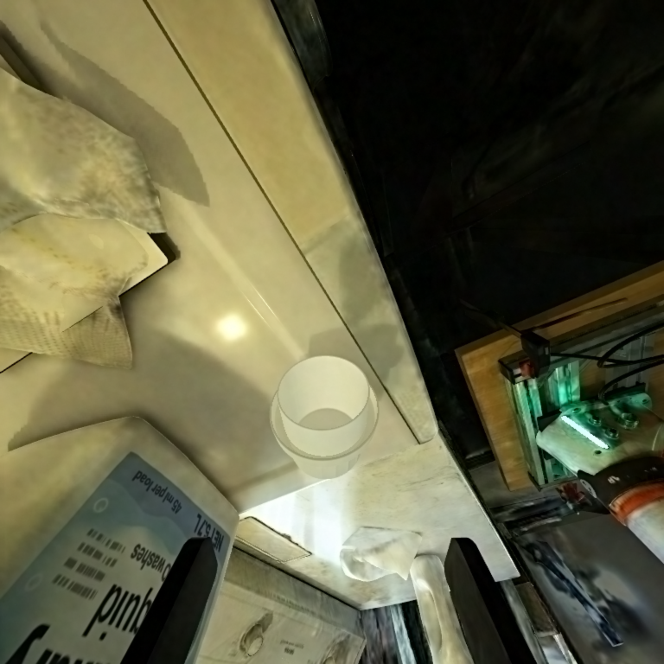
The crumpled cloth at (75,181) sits 8.9 cm from the camera.
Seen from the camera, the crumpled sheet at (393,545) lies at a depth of 49.1 cm.
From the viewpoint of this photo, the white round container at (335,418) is 18.4 cm away.
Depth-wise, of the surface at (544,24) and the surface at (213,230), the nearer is the surface at (213,230).
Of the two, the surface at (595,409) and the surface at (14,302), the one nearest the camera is the surface at (14,302).
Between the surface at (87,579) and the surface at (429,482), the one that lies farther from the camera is the surface at (429,482).
